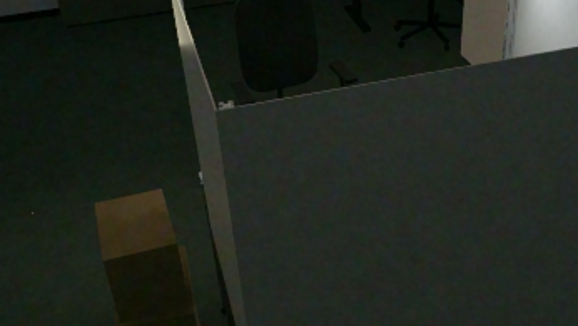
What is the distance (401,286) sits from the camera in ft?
6.157

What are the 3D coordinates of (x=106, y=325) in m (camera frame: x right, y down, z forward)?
(-0.887, 0.785, 3.491)

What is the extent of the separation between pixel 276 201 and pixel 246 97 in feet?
7.535

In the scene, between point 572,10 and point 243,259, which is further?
point 572,10

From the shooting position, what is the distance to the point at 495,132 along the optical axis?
66.81 inches

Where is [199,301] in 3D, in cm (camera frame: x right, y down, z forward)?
(-44.3, 68.8, 358.6)

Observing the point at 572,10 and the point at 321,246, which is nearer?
the point at 321,246

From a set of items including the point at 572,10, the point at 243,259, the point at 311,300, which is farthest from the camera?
the point at 572,10

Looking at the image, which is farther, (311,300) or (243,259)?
(311,300)

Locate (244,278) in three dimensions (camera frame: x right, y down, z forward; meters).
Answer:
(-0.106, 0.277, 1.742)

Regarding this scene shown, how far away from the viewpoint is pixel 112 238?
277.7 centimetres

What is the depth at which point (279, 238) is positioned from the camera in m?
1.705

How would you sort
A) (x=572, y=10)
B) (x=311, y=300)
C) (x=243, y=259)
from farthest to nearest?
(x=572, y=10) > (x=311, y=300) > (x=243, y=259)

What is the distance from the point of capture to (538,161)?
1770 millimetres

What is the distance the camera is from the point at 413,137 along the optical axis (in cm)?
165.1

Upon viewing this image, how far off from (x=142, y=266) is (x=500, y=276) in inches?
53.76

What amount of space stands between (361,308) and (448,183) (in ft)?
1.333

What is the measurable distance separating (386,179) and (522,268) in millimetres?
529

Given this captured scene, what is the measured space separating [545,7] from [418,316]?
4.106 feet

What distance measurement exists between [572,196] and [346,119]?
2.210 feet

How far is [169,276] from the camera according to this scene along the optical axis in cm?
278.6

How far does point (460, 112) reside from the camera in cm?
164.6

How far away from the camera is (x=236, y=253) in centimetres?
169.8
